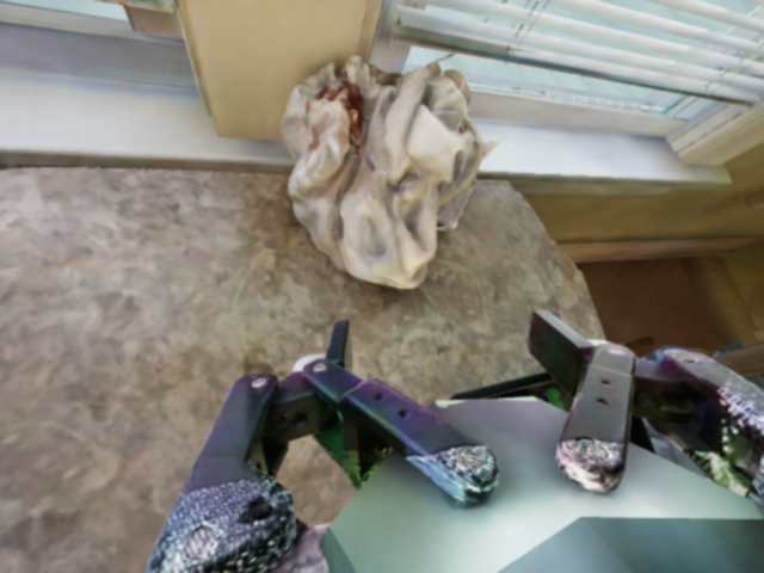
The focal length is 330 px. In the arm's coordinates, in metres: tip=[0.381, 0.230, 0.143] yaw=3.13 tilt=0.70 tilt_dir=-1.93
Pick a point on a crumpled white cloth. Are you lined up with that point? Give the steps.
Crumpled white cloth: at (388, 176)
Spot straight below the gripper: (374, 351)
Offset right in the image ≈ -0.006 m (measured in the arm's xy plane; from this camera angle, the point appears right of the landing spot)
Offset up in the image ≈ 0.114 m
Image right, in the arm's axes = (cos(yaw), sin(yaw)) = (cos(3.13), sin(3.13)) = (-1.000, 0.012)
Image up, in the arm's axes = (-sin(yaw), cos(yaw)) = (-0.012, -1.000)
Move = offset right × image right + offset up × image up = -0.006 × (-1.000, 0.012) + 0.114 × (-0.012, -1.000) = (0.005, -0.114) m
Target = tip + move = (0.381, 0.230) + (0.005, -0.114) = (0.386, 0.116) m
Distance to move = √(0.005² + (-0.114)²) = 0.114 m
Lined up (within 0.02 m)? 0.114 ≥ 0.02, so no
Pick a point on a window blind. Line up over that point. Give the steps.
Window blind: at (568, 60)
Spot straight below the gripper: (374, 351)
Offset right in the image ≈ 0.210 m
Offset up in the image ≈ 0.299 m
Image right, in the arm's axes = (cos(yaw), sin(yaw)) = (cos(3.13), sin(3.13)) = (-1.000, 0.012)
Image up, in the arm's axes = (-sin(yaw), cos(yaw)) = (-0.012, -1.000)
Move = offset right × image right + offset up × image up = 0.210 × (-1.000, 0.012) + 0.299 × (-0.012, -1.000) = (-0.214, -0.296) m
Target = tip + move = (0.381, 0.230) + (-0.214, -0.296) = (0.167, -0.066) m
Distance to move = √((-0.214)² + (-0.296)²) = 0.365 m
Lined up before moving (within 0.02 m)? 0.365 ≥ 0.02, so no
